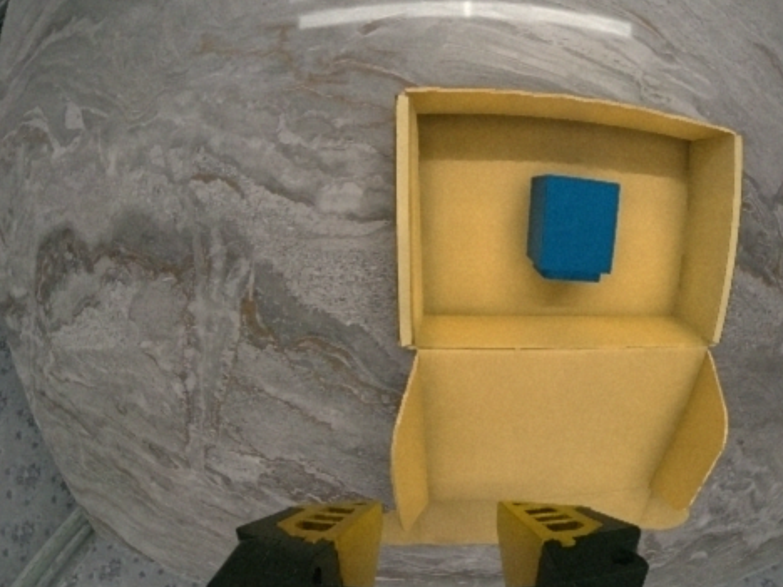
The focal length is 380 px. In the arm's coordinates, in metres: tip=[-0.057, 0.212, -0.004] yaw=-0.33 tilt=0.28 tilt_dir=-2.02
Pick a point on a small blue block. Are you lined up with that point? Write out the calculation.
Small blue block: pixel (579, 233)
Going straight down, the gripper lands at: (442, 446)
Error right in the image ~ 0.054 m
Error up in the image ~ 0.103 m
Image right, in the arm's axes = (cos(yaw), sin(yaw)) = (cos(-0.33), sin(-0.33)) = (0.946, -0.324)
Image up, in the arm's axes = (-sin(yaw), cos(yaw)) = (0.324, 0.946)
Move = error right * image right + error up * image up = 0.054 * (0.946, -0.324) + 0.103 * (0.324, 0.946) = (0.084, 0.080) m
Target = tip + move = (-0.057, 0.212) + (0.084, 0.080) = (0.027, 0.292) m
Distance to move = sqrt(0.084**2 + 0.080**2) = 0.116 m
Lined up (within 0.02 m)? 0.116 >= 0.02, so no
